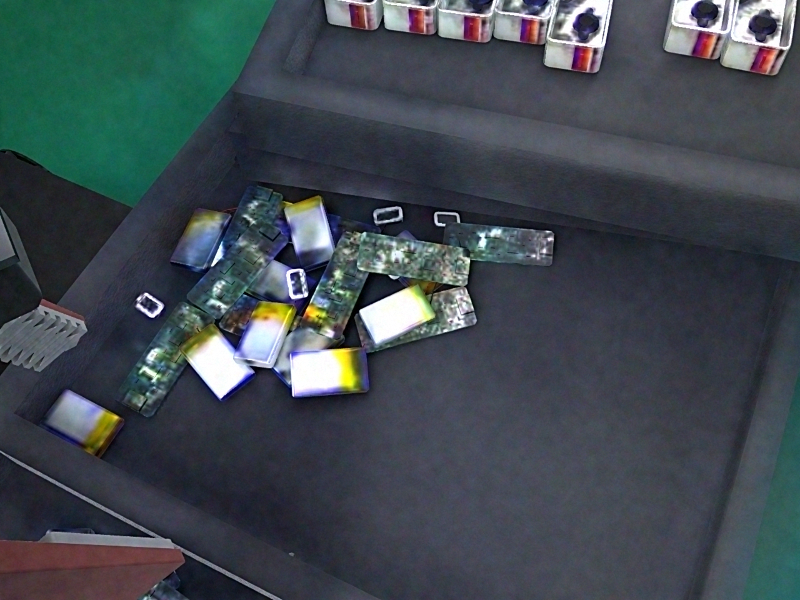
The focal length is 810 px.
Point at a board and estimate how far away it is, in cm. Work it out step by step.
Pixel: (526, 242)
Endpoints: (443, 238), (553, 249)
Span in the image = √((553 − 443)² + (249 − 238)²) = 111 px
Actual span ≈ 5.0 cm
Distance from the camera = focal length × actual span ÷ span in the image = 810 × 5.0 ÷ 111 = 36.5 cm
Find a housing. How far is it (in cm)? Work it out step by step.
Pixel: (568, 45)
Endpoints: (548, 27), (606, 38)
Span in the image = √((606 − 548)² + (38 − 27)²) = 59 px
Actual span ≈ 2.3 cm
Distance from the camera = focal length × actual span ÷ span in the image = 810 × 2.3 ÷ 59 = 31.6 cm
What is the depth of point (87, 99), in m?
1.374
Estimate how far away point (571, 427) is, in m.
0.328
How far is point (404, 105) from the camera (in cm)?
29.8
